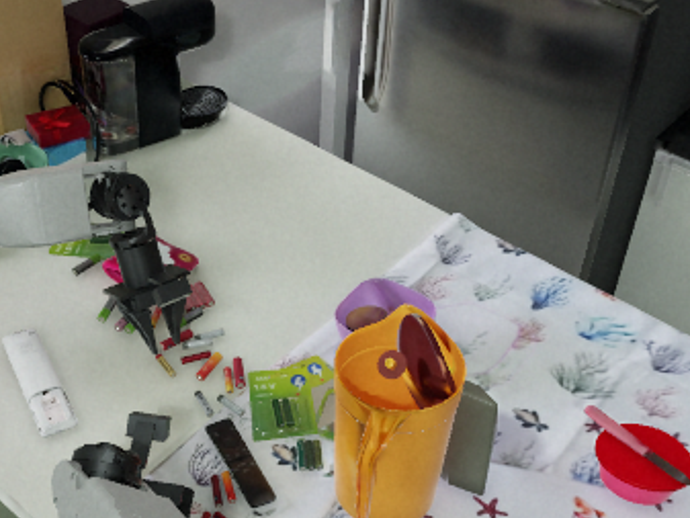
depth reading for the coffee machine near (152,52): 1.69 meters
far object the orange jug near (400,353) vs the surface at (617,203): The surface at (617,203)
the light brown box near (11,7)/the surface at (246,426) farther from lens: The light brown box near (11,7)
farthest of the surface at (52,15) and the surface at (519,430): The surface at (52,15)
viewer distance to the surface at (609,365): 1.44 meters
